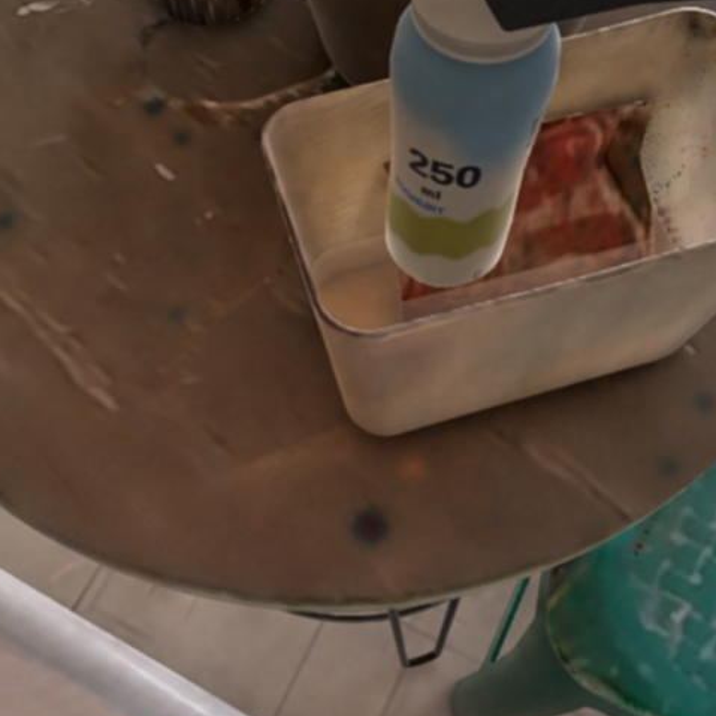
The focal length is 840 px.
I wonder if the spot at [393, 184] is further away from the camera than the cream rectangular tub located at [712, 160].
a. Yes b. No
b. No
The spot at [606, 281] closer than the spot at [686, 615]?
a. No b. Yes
b. Yes
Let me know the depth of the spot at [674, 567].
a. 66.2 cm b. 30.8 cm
a. 66.2 cm
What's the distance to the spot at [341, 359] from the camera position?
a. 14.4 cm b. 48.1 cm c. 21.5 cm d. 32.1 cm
d. 32.1 cm
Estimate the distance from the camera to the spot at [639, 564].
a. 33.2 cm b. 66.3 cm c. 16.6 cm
b. 66.3 cm
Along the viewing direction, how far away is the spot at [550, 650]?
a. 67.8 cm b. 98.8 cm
a. 67.8 cm
